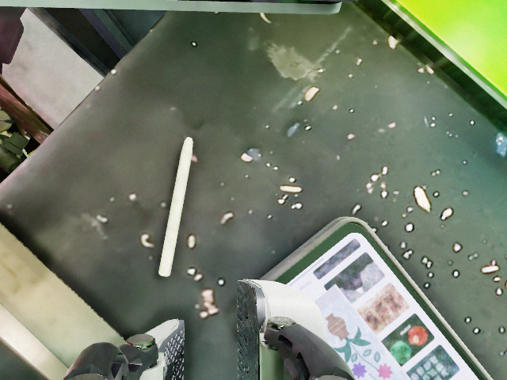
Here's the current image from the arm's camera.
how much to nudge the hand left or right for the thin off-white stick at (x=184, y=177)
Left: 0.5 inches

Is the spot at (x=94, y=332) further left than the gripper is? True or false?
True

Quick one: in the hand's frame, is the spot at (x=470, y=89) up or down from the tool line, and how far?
Up: 4.7 inches

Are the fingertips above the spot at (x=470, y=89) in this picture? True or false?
False

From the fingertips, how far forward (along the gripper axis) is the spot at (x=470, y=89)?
0.9 inches

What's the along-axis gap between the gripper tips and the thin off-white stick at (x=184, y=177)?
0.8 inches

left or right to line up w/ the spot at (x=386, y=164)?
Right

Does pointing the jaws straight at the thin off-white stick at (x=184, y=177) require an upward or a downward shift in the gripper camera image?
Up

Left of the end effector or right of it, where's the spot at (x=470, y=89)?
Right

